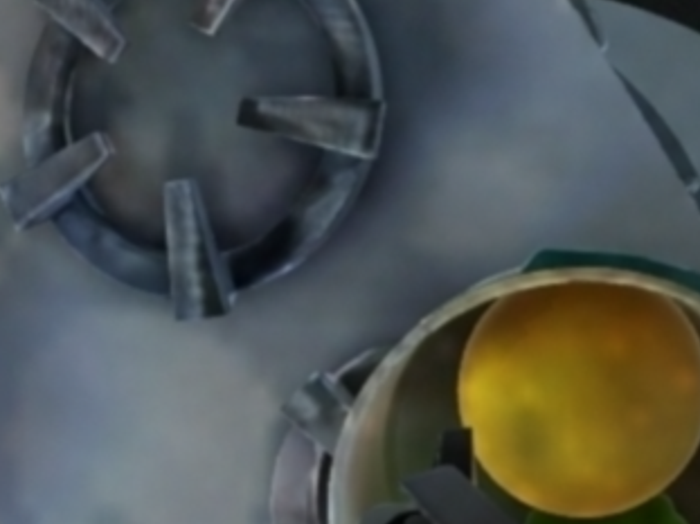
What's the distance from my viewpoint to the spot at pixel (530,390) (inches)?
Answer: 7.0in
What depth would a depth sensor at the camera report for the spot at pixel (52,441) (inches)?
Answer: 12.2in
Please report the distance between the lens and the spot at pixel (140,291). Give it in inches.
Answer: 11.0in
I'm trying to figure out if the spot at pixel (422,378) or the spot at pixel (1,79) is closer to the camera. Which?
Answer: the spot at pixel (422,378)
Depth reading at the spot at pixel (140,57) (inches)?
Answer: 11.2in
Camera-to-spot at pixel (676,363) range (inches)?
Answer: 6.9in
